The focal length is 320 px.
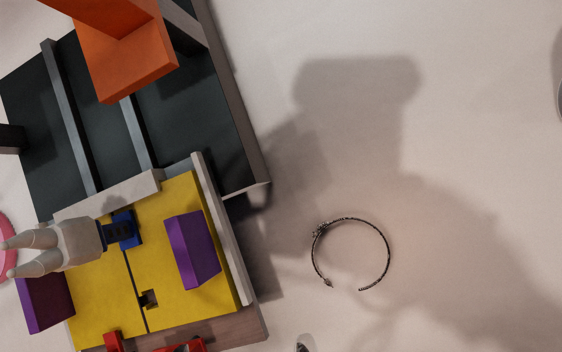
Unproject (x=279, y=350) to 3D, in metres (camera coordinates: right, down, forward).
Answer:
(-0.002, 0.134, 0.242)

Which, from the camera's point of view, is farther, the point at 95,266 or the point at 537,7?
the point at 95,266

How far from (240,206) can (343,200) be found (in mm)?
80

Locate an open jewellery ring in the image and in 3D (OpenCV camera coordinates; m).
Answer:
[327, 281], at (0.033, 0.075, 0.226)

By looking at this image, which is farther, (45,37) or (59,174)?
(45,37)

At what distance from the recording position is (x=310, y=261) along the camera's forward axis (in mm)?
233

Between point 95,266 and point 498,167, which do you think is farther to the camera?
point 95,266

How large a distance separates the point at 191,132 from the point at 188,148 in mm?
11

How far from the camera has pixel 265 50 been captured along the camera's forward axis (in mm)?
238

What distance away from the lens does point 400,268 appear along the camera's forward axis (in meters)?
0.215

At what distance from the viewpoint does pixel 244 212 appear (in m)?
0.247

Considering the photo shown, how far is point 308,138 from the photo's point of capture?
0.758ft

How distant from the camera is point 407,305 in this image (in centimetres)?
21.4

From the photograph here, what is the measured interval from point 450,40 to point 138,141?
0.220 metres

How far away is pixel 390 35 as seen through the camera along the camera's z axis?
213 millimetres

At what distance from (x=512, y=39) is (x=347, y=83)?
100 millimetres

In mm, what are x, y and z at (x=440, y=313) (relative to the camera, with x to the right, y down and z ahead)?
(105, 90, 208)

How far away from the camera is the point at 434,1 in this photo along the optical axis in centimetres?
20.4
